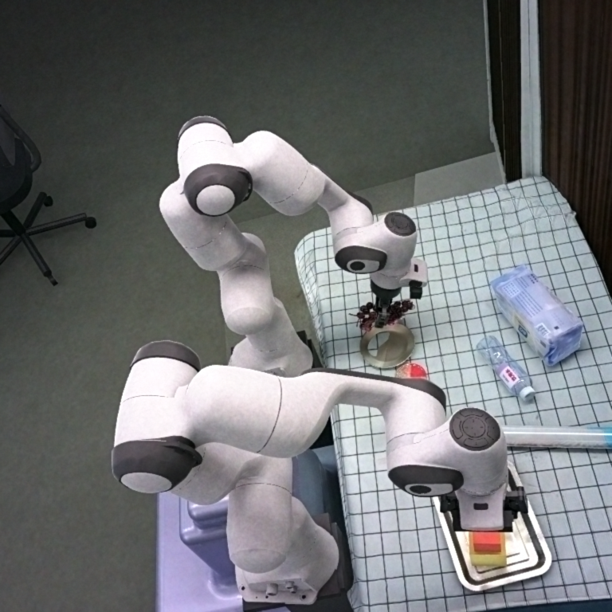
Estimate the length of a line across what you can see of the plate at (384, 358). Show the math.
Actual size ≈ 14.0 cm
Opposite edges: (359, 349), (415, 341)
Size in pixels = √((415 - 359)² + (349 - 341)²) = 57 px
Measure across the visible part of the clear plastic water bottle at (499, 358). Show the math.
Actual size ≈ 15.5 cm
Opposite edges: (482, 338), (523, 388)
Size in pixels = √((523 - 482)² + (388 - 338)²) = 65 px
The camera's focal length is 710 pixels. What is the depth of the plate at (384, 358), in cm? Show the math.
Distance from the camera = focal length · actual size / size in pixels = 710 · 14.0 / 57 = 174.4 cm
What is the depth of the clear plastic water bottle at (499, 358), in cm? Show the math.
Distance from the camera = focal length · actual size / size in pixels = 710 · 15.5 / 65 = 169.3 cm
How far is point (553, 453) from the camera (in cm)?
151.8
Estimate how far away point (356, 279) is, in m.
1.942
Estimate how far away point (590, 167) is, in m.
1.715
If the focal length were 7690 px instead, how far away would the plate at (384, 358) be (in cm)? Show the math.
Distance from the camera = focal length · actual size / size in pixels = 7690 · 14.0 / 57 = 1888.8 cm
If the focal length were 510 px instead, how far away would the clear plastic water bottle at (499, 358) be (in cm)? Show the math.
Distance from the camera = focal length · actual size / size in pixels = 510 · 15.5 / 65 = 121.6 cm
